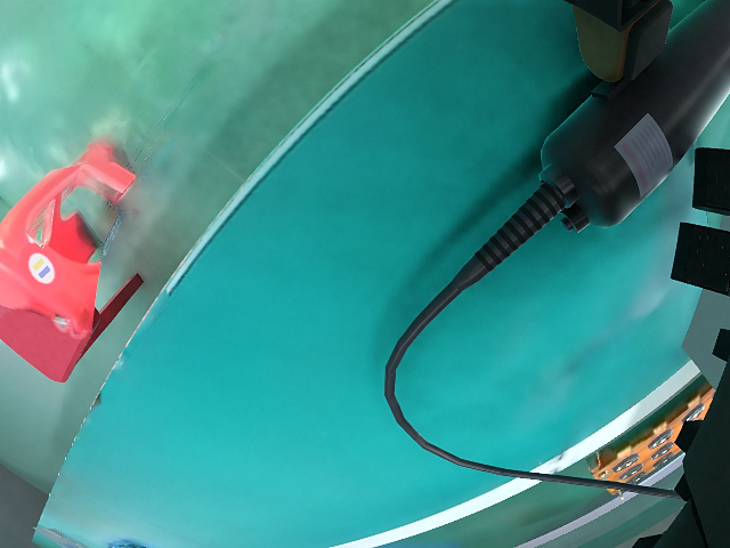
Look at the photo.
The distance from the camera to the black screwdriver cable at (532, 217) is 3.8 inches.
From the look of it, the red stool at (42, 330) is 18.2 inches from the camera.
The camera depth at point (81, 329) is 17.6 inches.
The range from the camera to point (623, 169) is 3.1 inches.
A straight line from the red stool at (42, 330) to the black screwdriver cable at (532, 217) would be 29.1 inches long.
